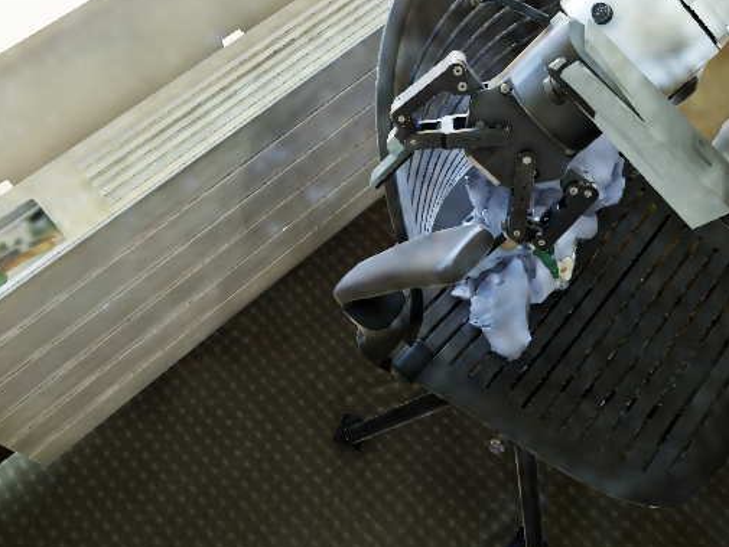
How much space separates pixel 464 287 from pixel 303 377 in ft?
1.72

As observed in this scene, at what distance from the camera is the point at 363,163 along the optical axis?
1.21 meters

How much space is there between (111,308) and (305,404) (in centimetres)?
51.8

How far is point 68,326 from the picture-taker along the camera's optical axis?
92.7cm

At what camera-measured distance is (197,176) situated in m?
0.90

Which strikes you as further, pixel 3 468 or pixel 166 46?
pixel 3 468

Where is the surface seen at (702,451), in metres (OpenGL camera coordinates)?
(0.409, -0.215, -0.872)

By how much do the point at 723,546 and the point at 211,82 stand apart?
1.16m

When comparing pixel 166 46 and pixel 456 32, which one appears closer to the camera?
pixel 456 32

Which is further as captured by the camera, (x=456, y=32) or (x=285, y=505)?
(x=285, y=505)

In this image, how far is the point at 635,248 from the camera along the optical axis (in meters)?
1.01

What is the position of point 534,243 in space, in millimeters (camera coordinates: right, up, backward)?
(122, 22, -521)

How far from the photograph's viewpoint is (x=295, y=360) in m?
1.43

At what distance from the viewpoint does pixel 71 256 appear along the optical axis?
835 millimetres

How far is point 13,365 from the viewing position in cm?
90.0

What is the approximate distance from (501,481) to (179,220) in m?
0.77

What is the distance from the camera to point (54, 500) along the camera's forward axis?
4.293ft

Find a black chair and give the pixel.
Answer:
(531, 377)
